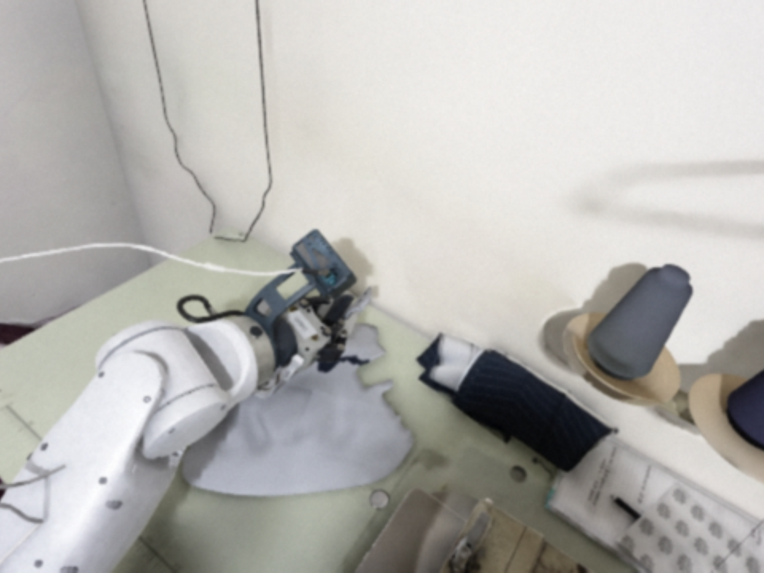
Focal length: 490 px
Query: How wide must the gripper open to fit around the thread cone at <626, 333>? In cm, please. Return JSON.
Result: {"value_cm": 5.9}
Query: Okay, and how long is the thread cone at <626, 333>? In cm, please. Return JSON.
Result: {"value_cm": 13.5}
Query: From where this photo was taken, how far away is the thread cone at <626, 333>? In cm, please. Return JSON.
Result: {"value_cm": 48.7}
